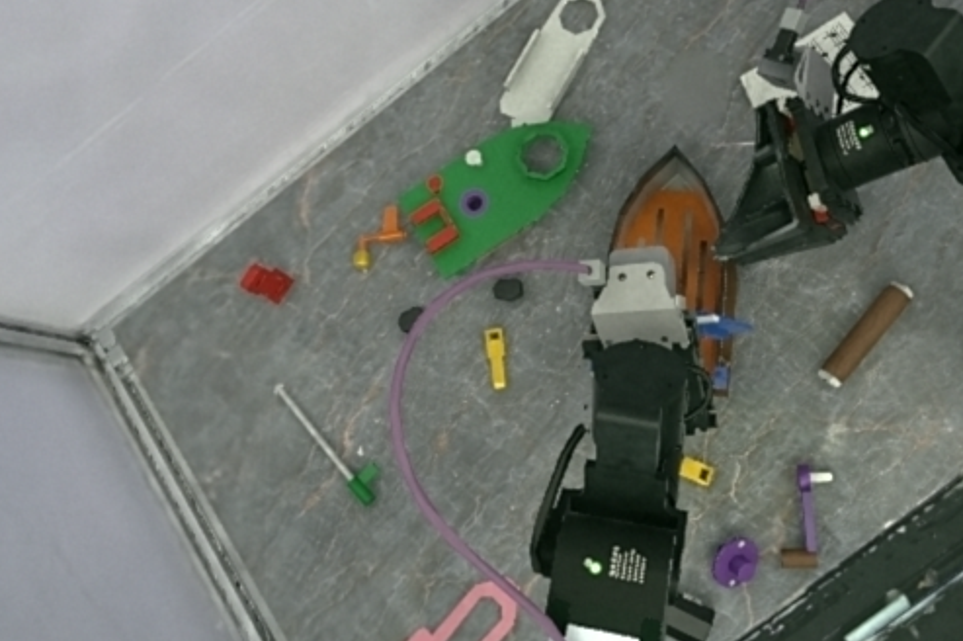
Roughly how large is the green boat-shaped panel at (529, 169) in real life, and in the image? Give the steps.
True size ~ 22.4 cm
Opposite edges: (421, 242), (591, 129)
Size in pixels = sqrt((591 - 421)**2 + (242 - 129)**2) = 204 px
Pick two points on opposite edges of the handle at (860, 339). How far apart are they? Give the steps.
True size ~ 12.3 cm
Opposite edges: (826, 382), (905, 285)
Size in pixels = sqrt((905 - 826)**2 + (382 - 285)**2) = 125 px
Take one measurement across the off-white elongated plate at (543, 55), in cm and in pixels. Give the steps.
True size ~ 7.0 cm
Opposite edges: (526, 45), (576, 73)
Size in pixels = sqrt((576 - 526)**2 + (73 - 45)**2) = 57 px
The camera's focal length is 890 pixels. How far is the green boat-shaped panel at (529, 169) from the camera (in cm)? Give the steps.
Depth = focal length * true size / size in pixels = 890 * 22.4 / 204 = 97.7 cm
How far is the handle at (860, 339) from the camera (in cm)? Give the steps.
Depth = focal length * true size / size in pixels = 890 * 12.3 / 125 = 87.6 cm
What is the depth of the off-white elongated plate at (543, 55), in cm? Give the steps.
Depth = focal length * true size / size in pixels = 890 * 7.0 / 57 = 109.3 cm
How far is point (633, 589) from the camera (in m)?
0.500
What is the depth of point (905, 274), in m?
0.904
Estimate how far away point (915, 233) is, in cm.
91.0
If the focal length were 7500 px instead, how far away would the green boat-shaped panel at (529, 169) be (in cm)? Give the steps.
Depth = focal length * true size / size in pixels = 7500 * 22.4 / 204 = 823.5 cm
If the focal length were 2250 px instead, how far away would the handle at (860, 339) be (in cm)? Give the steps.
Depth = focal length * true size / size in pixels = 2250 * 12.3 / 125 = 221.4 cm
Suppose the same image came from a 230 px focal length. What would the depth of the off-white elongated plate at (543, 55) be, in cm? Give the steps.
Depth = focal length * true size / size in pixels = 230 * 7.0 / 57 = 28.2 cm
